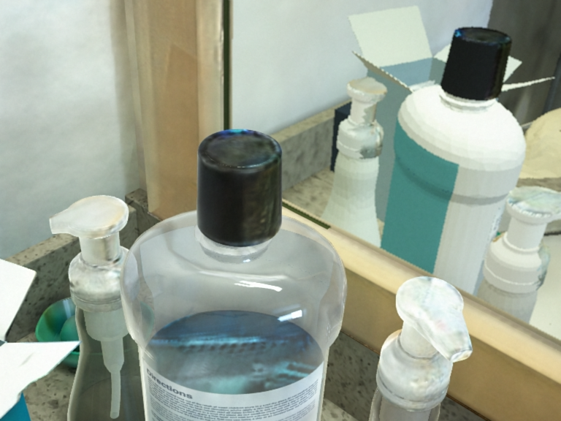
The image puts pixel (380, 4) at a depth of 0.36m.
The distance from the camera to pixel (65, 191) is 0.55m.
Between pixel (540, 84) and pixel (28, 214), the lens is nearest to pixel (540, 84).
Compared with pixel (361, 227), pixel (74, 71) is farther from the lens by 0.07m.
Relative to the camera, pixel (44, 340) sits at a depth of 0.53m.
